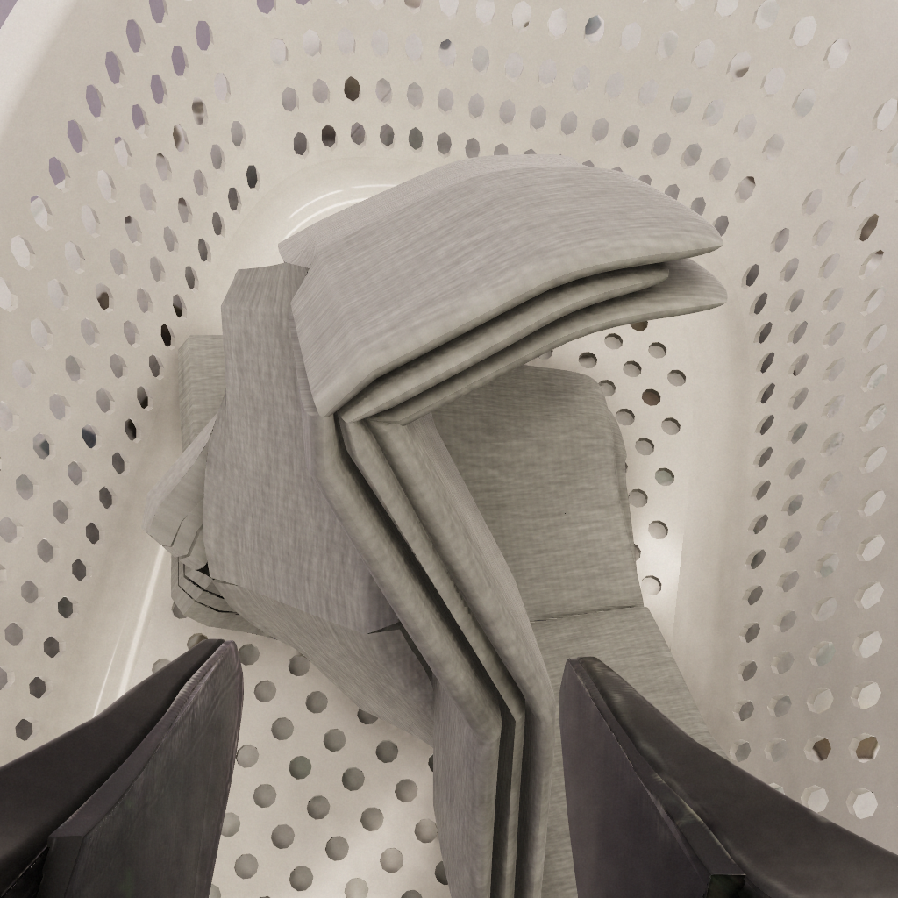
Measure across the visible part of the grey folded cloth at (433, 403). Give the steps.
Physical size ≈ 14.0 cm
Endpoints: (432, 169), (437, 834)
Apparent size = √((437 − 432)² + (834 − 169)²) = 665 px
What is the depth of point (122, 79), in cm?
26.8
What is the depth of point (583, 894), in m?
0.128
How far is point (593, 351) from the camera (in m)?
0.330
